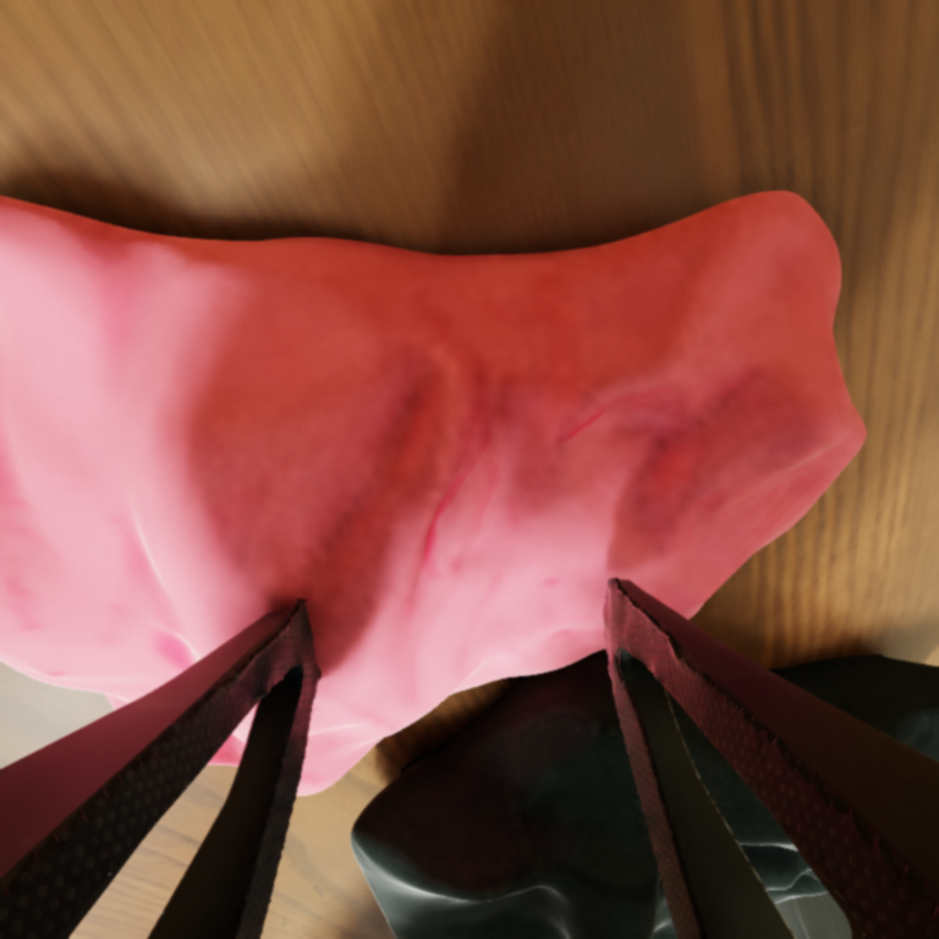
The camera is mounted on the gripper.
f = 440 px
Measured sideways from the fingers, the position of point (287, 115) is 1.3 inches to the left.
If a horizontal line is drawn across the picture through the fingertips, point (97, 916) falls below it.
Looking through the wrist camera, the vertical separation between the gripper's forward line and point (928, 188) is 3.4 inches up.
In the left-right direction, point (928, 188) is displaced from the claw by 5.5 inches to the right.
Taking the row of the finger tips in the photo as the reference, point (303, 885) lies below it.
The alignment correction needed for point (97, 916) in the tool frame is 6.2 inches to the left and 7.3 inches down.
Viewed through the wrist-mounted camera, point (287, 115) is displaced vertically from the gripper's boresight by 3.7 inches up.
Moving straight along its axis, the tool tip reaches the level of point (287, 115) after 1.5 inches.
